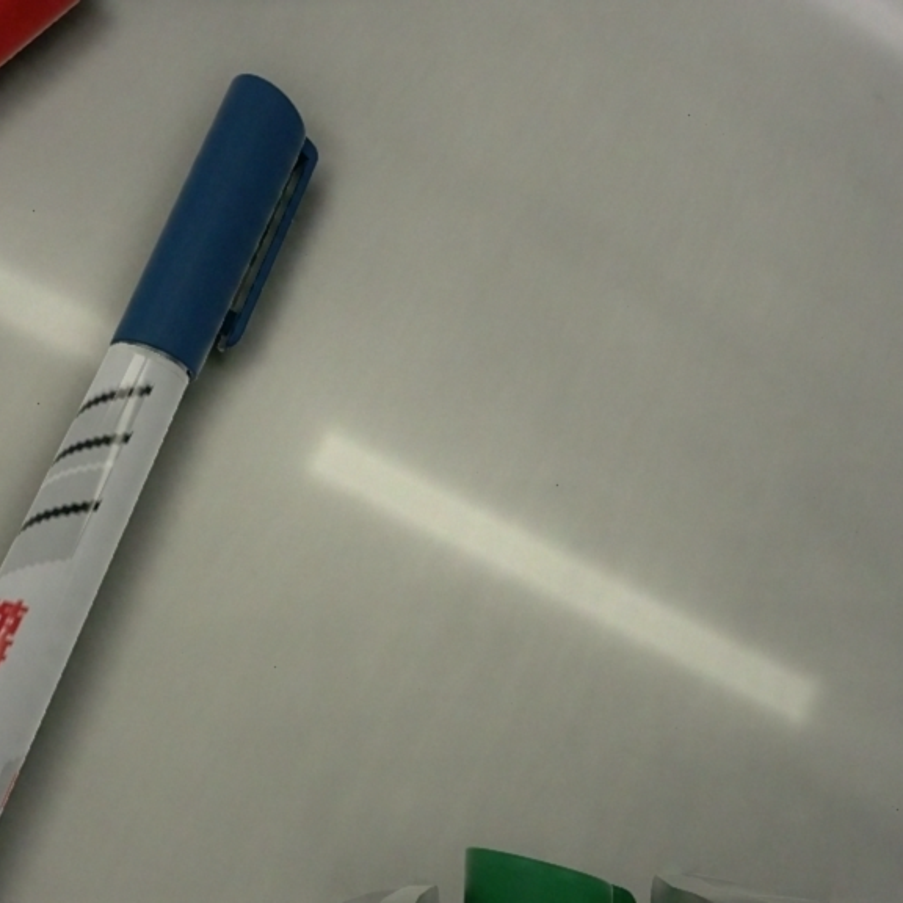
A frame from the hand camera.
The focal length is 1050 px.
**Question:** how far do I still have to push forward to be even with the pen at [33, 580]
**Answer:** 3.6 centimeters

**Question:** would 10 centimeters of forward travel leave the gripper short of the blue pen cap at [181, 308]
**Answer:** nope

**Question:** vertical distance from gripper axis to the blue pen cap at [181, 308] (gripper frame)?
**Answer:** up 2.6 centimeters

